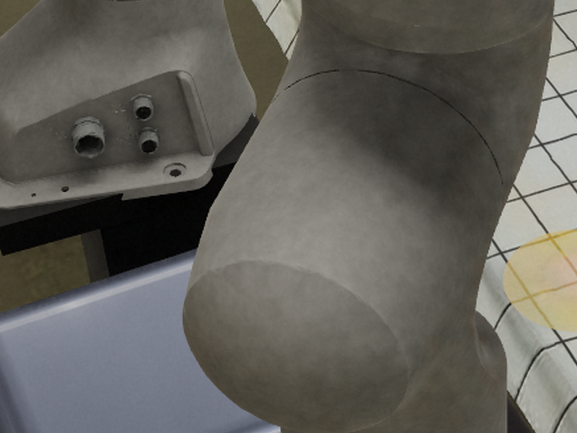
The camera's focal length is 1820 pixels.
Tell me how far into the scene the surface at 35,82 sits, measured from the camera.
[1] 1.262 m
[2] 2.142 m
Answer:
[1]
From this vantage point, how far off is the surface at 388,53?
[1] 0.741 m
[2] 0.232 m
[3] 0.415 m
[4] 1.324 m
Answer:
[1]
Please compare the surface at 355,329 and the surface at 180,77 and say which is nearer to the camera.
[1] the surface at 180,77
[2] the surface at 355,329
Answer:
[2]
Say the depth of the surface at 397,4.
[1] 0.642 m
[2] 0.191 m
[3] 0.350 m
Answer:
[1]
